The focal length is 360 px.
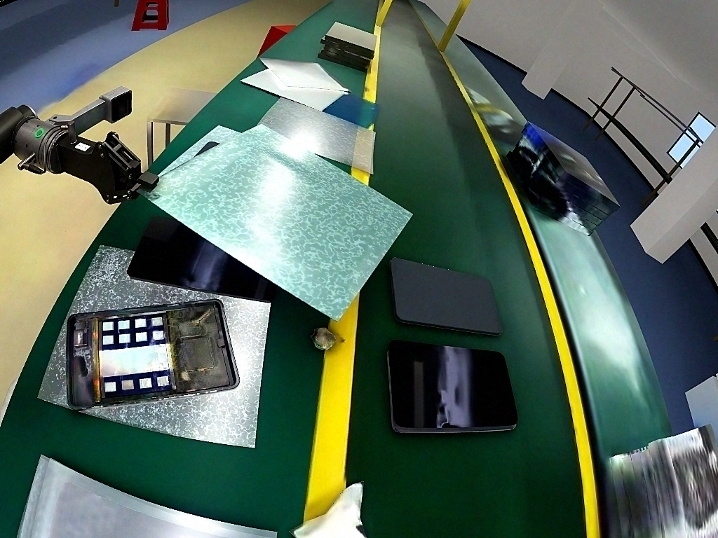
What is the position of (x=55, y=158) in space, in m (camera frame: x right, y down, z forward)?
(-0.360, -0.131, 0.299)

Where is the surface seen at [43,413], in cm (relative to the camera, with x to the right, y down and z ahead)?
(-33.3, 15.3, 24.7)

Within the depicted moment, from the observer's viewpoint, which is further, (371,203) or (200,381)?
(371,203)

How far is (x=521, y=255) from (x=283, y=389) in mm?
589

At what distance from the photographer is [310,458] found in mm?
338

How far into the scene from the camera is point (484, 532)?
33.6 cm

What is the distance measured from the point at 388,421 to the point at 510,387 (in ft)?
0.667

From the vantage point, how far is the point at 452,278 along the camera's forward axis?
577 mm

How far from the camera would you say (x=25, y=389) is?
0.250m

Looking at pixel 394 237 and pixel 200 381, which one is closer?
pixel 200 381

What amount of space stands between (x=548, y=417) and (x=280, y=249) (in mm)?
478

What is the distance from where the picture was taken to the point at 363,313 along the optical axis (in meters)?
0.488

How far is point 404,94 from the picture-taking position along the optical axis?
3.624 feet

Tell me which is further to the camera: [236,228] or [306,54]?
[306,54]

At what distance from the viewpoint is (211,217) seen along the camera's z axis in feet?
1.127

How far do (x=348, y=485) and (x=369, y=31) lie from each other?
6.580ft

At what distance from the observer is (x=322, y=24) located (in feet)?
4.732
